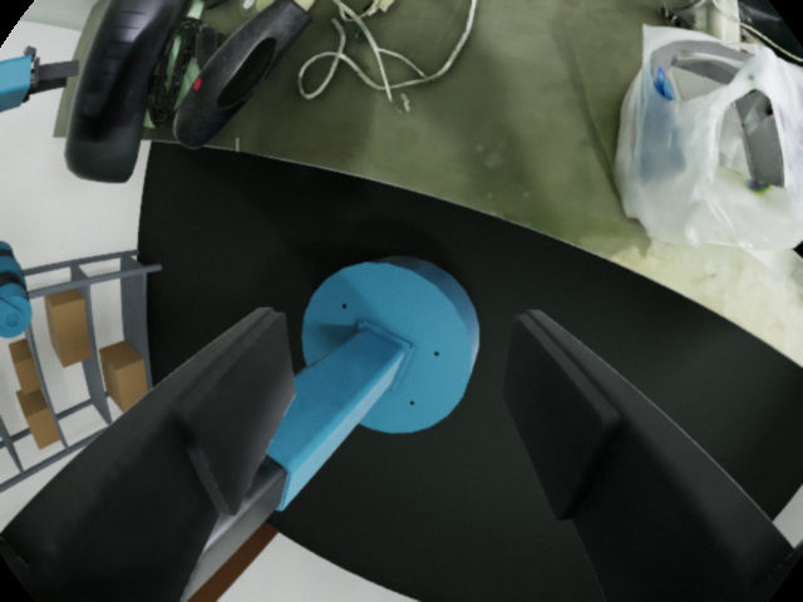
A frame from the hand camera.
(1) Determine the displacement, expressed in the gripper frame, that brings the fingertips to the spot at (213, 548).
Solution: Using the gripper's own axes, the move from the fingertips to the spot at (213, 548) is 9.1 inches left, 13.3 inches down and 3.9 inches forward.
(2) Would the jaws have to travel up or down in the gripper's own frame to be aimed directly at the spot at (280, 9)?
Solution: In the tool frame, pointing straight at the spot at (280, 9) requires the gripper to move up.
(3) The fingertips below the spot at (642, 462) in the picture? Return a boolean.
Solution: False.
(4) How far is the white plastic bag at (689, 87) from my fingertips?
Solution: The white plastic bag at (689, 87) is 10.3 inches away.
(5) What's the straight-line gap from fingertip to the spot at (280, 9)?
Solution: 15.5 inches.
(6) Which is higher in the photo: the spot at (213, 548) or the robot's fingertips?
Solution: The robot's fingertips are higher in the photo.
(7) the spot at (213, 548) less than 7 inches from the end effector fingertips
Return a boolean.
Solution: false
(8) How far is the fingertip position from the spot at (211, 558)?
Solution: It's 17.4 inches.
